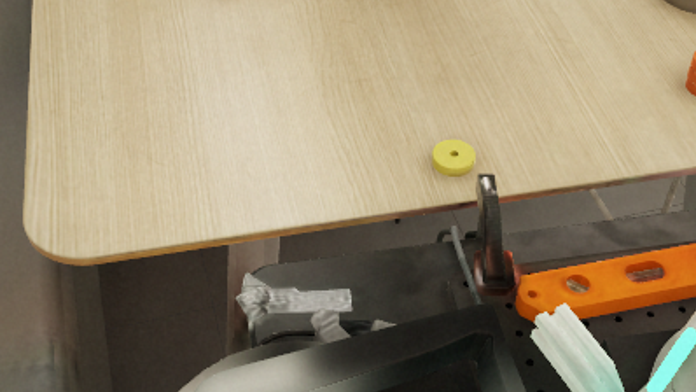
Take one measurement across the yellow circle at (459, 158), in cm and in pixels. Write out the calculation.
Physical size ≈ 3.6 cm
Edges: (432, 158), (475, 158)
Apparent size = 475 - 432 = 43 px
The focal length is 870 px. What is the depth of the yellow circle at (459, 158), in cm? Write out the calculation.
Depth = focal length × physical size / apparent size = 870 × 3.6 / 43 = 72.8 cm
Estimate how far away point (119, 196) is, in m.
0.70
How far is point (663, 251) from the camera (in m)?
0.66
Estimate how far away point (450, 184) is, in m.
0.72
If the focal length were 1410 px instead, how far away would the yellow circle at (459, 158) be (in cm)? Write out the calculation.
Depth = focal length × physical size / apparent size = 1410 × 3.6 / 43 = 118.0 cm
